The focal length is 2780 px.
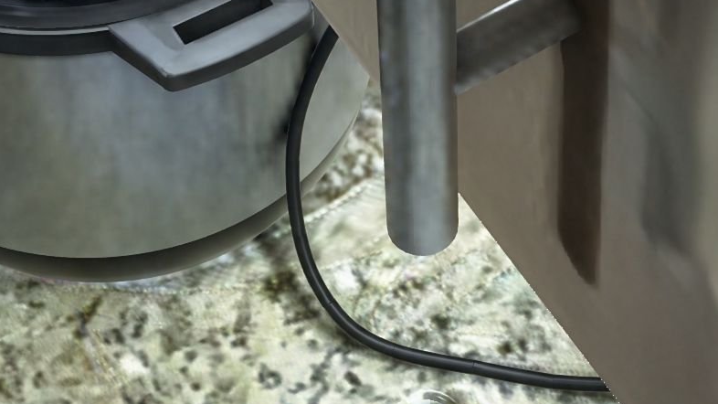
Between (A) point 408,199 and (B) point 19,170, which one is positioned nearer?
(A) point 408,199

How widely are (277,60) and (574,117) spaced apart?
67.0 centimetres

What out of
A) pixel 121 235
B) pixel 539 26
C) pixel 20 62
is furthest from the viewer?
pixel 121 235

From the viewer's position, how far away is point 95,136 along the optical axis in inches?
42.87

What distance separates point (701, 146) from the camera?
397 millimetres

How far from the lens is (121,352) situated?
46.42 inches

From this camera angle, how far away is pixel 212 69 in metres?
1.032

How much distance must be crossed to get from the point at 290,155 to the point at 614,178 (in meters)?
0.713

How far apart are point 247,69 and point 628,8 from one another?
0.698 metres

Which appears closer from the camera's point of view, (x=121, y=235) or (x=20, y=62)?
(x=20, y=62)

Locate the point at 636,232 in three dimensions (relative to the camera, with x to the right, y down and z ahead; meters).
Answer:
(0.043, 0.005, 0.435)

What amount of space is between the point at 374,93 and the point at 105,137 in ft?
0.654

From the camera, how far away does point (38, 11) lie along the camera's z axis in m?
1.049

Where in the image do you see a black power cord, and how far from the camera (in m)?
(578,381), 1.154 m

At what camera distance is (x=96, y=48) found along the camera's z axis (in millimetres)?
1045

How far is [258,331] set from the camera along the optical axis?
46.60 inches

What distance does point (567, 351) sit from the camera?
1.174m

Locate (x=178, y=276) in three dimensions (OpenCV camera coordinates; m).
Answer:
(-0.078, 0.032, 1.201)
